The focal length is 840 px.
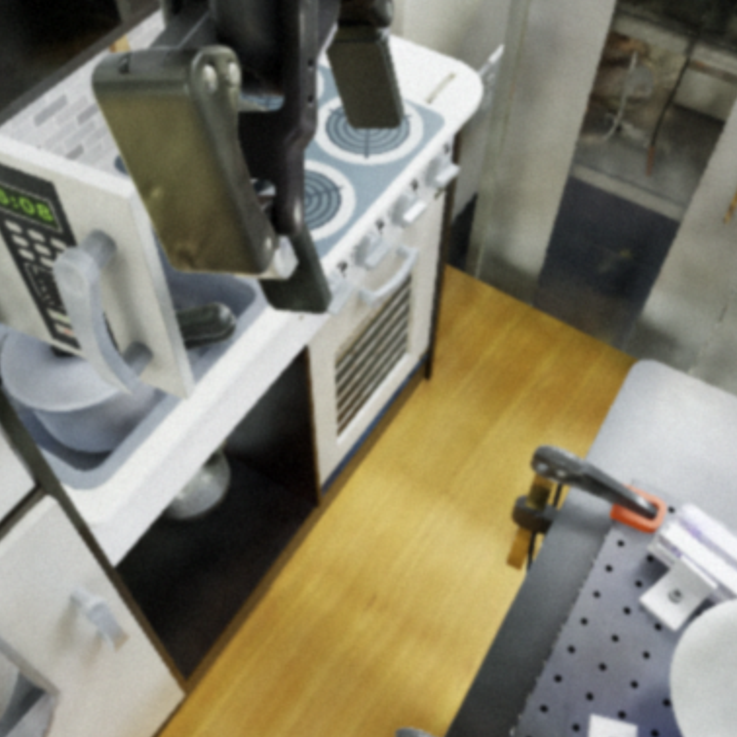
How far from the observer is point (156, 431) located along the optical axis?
2.245 ft

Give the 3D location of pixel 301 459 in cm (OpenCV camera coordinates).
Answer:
(-8.5, 11.5, 105.9)

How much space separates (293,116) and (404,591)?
99.0 cm

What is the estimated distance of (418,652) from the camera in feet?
3.586

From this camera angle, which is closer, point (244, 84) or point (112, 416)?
point (244, 84)

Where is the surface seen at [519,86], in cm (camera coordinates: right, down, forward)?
(22.8, -42.5, 129.4)

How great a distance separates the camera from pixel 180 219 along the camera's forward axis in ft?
0.706

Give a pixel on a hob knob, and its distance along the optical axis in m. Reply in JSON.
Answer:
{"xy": [373, 246], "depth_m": 0.870}

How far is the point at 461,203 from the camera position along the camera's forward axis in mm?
1805

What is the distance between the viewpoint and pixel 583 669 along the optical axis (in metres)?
0.617

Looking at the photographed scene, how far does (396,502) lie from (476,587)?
0.170 m

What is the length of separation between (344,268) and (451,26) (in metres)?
0.675

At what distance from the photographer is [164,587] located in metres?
1.080

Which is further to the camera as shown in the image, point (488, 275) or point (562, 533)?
point (488, 275)

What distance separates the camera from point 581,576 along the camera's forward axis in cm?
67.3

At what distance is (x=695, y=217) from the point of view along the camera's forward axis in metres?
1.273

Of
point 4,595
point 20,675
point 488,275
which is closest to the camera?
point 4,595

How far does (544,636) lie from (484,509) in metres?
0.574
